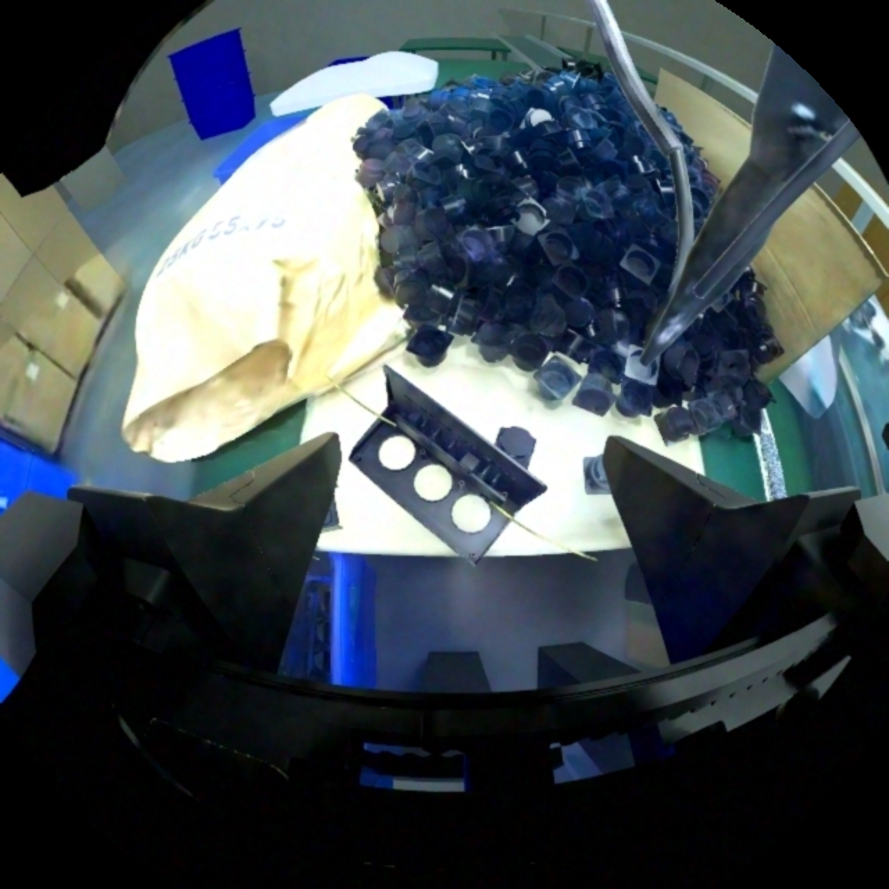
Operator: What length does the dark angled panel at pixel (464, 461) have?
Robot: Approximately 18.0 centimeters.
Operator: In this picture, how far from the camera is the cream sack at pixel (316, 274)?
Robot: Around 29.9 centimeters.
